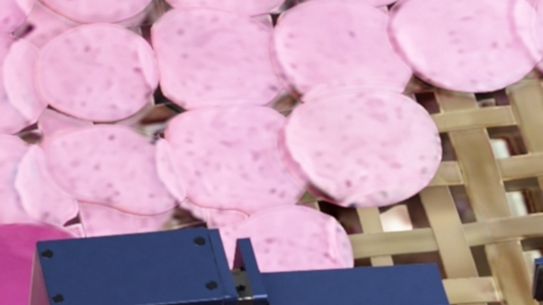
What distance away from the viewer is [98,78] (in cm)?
220.9

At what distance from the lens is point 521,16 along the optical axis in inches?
88.47

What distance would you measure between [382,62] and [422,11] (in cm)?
4.5

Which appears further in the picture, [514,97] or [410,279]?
[514,97]

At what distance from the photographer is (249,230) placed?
7.040 feet

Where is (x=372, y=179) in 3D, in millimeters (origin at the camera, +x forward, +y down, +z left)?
(2172, 14, -53)

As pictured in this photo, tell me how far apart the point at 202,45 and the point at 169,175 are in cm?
9.3

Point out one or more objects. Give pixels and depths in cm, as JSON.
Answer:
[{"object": "pink disc", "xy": [236, 173], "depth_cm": 217.2}]

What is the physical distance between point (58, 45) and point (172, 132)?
0.084m

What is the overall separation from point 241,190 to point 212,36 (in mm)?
108

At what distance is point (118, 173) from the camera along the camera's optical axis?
217.1cm

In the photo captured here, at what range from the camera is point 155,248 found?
1.815 m

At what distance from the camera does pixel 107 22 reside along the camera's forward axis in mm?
2242

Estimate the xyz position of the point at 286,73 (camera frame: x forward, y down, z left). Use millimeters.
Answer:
(2213, -42, -8)

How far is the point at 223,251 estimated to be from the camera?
1.818m

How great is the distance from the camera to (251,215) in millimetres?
2155

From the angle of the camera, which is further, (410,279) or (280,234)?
(280,234)
